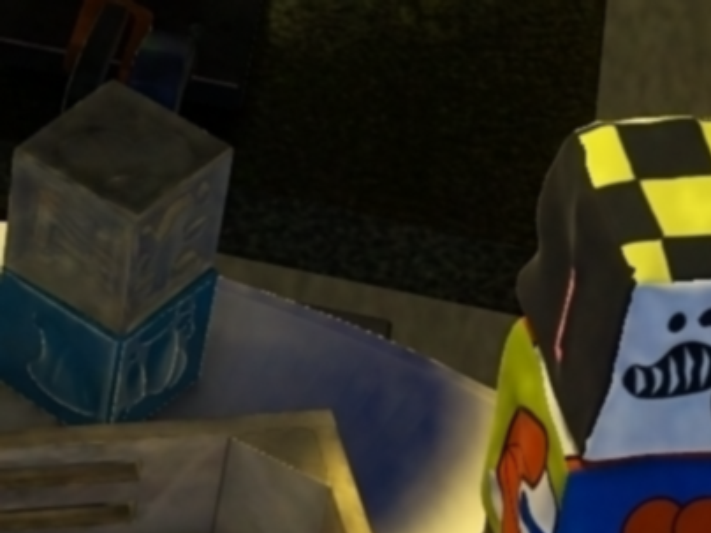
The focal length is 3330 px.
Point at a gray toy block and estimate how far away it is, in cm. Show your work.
Position in the image: (88, 182)
Edges: (59, 298), (171, 110)
Size in pixels = √((171 - 59)² + (298 - 110)²) = 219 px
Physical size ≈ 7.5 cm
Distance = focal length × physical size / size in pixels = 3330 × 7.5 / 219 = 114.0 cm
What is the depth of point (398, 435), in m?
1.209
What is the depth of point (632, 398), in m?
0.952
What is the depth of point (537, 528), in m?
1.009
